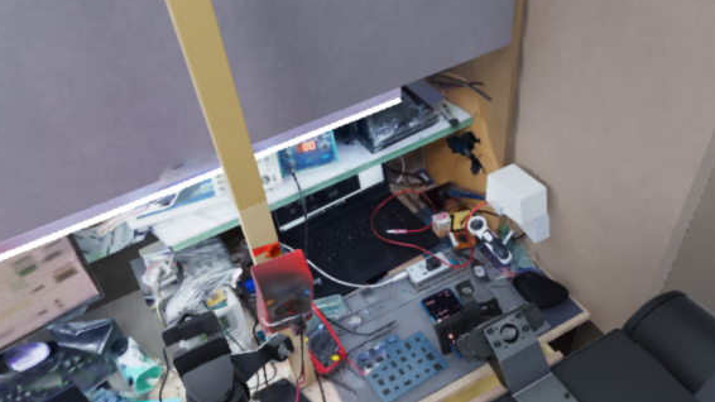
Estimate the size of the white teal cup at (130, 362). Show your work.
Actual size ≈ 12.3 cm
Edge pixels: (113, 343), (152, 385)
Apparent size = √((152 - 113)² + (385 - 343)²) = 57 px
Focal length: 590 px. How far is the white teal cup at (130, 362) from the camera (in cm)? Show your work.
Depth = focal length · actual size / apparent size = 590 · 12.3 / 57 = 127.3 cm
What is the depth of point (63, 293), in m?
1.20
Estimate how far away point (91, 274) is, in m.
1.22
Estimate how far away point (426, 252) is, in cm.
139.5
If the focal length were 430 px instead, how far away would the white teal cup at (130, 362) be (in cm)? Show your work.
Depth = focal length · actual size / apparent size = 430 · 12.3 / 57 = 92.8 cm
